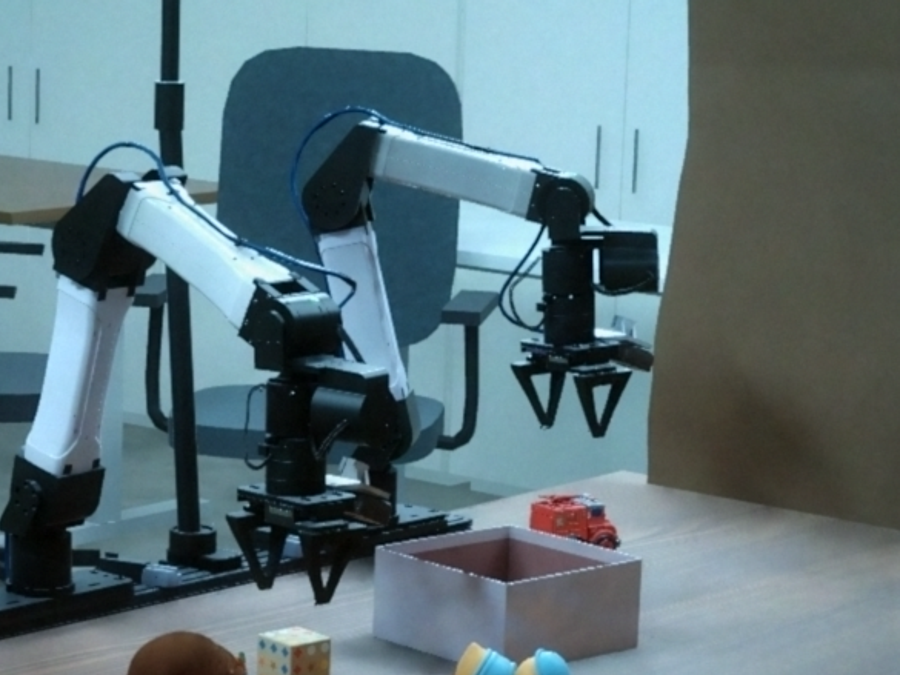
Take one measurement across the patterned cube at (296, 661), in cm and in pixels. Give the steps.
True span ≈ 6.9 cm
Edges: (256, 661), (330, 661)
Apparent span = 330 - 256 = 74 px
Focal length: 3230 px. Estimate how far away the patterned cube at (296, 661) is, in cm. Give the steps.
Depth = focal length · true span / apparent span = 3230 · 6.9 / 74 = 301.2 cm
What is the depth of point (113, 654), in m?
3.124
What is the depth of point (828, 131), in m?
3.771
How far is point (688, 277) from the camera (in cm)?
392.4
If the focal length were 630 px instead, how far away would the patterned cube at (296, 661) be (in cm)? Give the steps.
Depth = focal length · true span / apparent span = 630 · 6.9 / 74 = 58.7 cm
